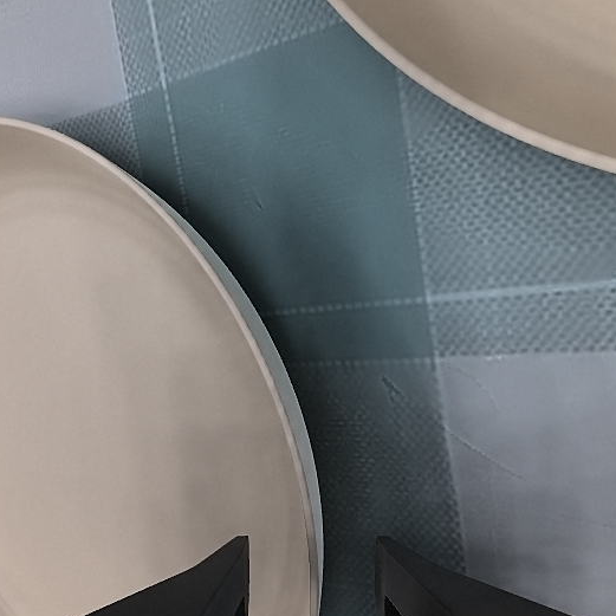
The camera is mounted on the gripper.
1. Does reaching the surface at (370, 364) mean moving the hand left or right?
Right
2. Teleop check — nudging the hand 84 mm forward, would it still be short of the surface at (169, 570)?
No
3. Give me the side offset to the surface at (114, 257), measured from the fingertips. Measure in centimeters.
Left 5.4 cm
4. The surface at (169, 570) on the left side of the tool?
Yes
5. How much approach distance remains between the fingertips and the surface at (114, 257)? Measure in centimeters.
4.7 cm
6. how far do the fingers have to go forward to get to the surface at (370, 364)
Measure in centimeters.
1.1 cm
